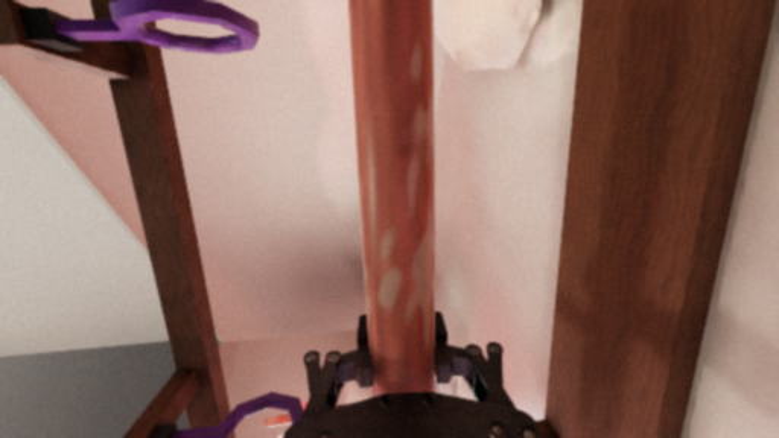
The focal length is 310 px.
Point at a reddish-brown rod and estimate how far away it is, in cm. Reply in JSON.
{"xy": [406, 186], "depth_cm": 12.2}
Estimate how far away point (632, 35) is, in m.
0.16
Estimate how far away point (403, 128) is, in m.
0.12
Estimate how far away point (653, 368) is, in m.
0.16
